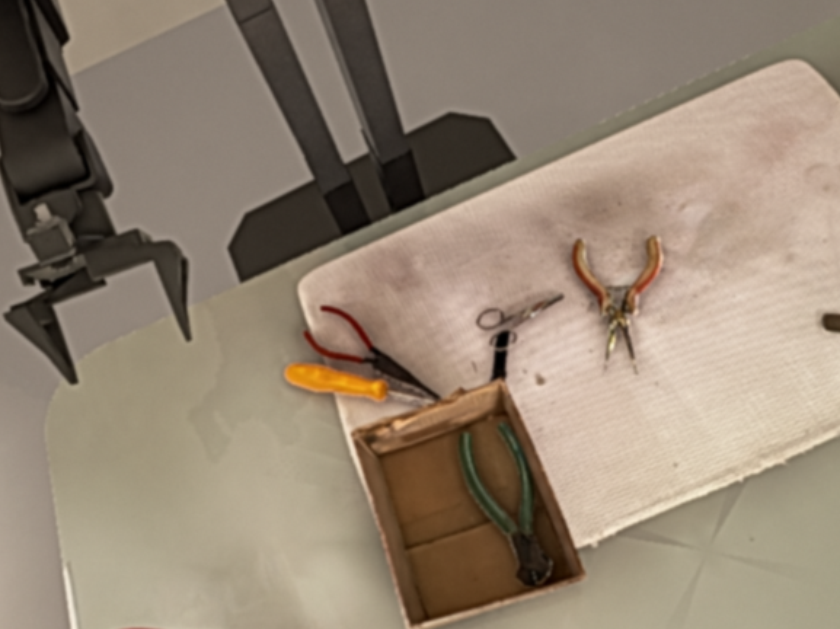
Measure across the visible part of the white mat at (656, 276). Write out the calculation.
Real size ≈ 36.6 cm
Edge pixels: (597, 142), (745, 475)
Apparent size = √((745 - 597)² + (475 - 142)²) = 364 px
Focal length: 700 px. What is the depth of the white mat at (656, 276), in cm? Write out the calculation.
Depth = focal length × real size / apparent size = 700 × 36.6 / 364 = 70.4 cm
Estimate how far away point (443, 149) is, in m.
1.431
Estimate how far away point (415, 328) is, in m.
0.704
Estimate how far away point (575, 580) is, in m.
0.500
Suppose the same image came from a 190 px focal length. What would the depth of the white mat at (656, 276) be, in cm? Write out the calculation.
Depth = focal length × real size / apparent size = 190 × 36.6 / 364 = 19.1 cm
